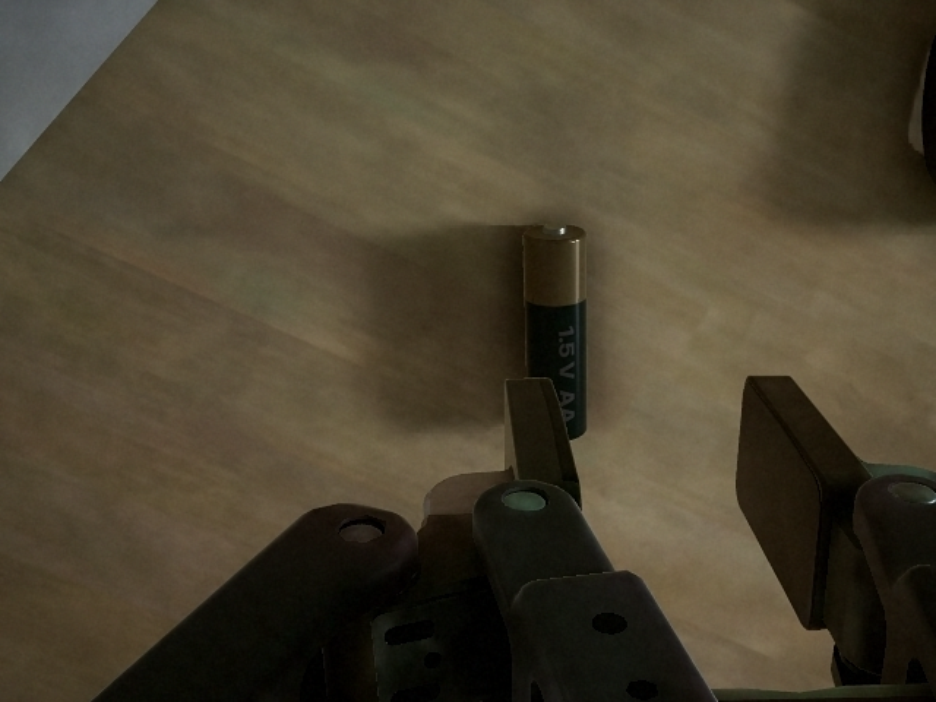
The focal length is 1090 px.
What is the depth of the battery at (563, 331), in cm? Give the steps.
Real span ≈ 1.4 cm
Opposite edges: (525, 332), (586, 331)
Span in the image = √((586 - 525)² + (332 - 331)²) = 61 px
Distance from the camera = focal length × real span / span in the image = 1090 × 1.4 / 61 = 25.0 cm
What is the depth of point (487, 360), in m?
0.260
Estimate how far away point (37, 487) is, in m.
0.270
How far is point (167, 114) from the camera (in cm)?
23.7
